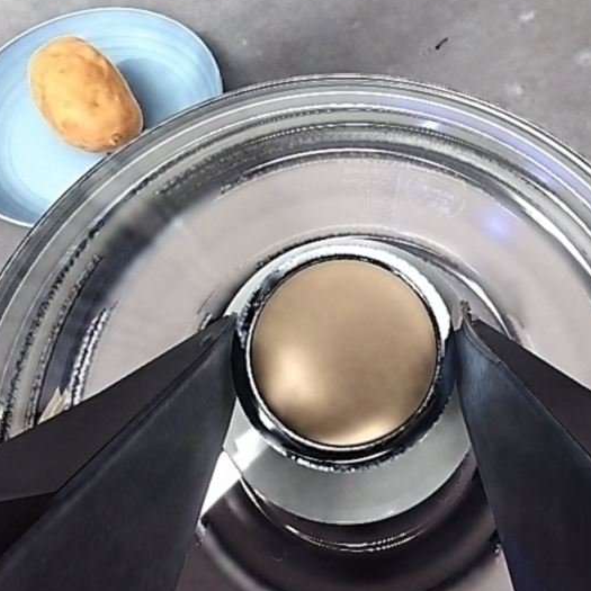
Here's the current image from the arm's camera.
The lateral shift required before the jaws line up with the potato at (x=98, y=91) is 6.7 inches left.
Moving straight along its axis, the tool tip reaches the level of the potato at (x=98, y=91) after 9.1 inches.
